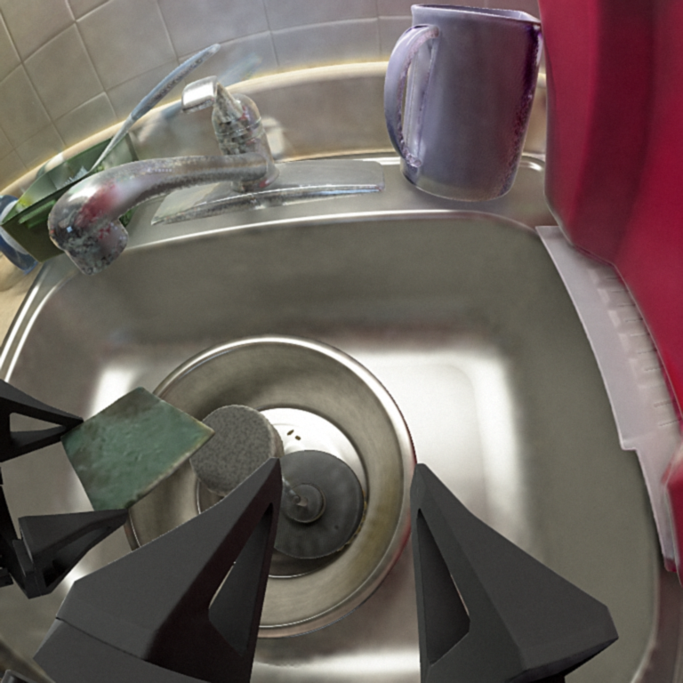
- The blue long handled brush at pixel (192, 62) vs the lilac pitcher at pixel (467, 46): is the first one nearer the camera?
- nope
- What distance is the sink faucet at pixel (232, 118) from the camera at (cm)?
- 22.5 centimeters
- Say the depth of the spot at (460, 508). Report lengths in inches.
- 2.8 inches
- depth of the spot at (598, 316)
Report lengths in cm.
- 17.8 centimeters
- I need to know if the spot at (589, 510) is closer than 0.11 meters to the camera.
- nope
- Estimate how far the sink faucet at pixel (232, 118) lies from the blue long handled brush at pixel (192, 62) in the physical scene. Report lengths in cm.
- 9.3 centimeters
